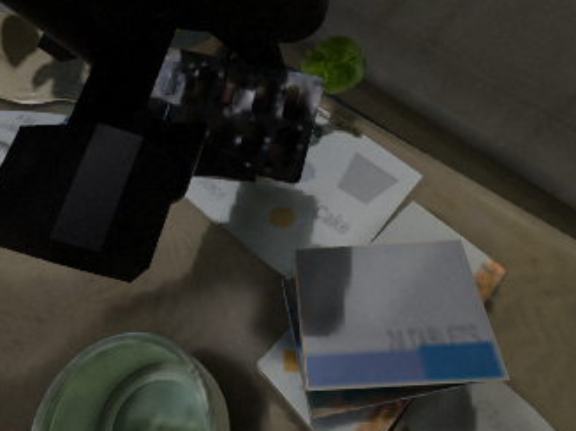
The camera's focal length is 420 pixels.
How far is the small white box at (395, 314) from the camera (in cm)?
22.4
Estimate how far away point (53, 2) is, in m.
0.119
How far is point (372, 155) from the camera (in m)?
0.401
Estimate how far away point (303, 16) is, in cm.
10.5
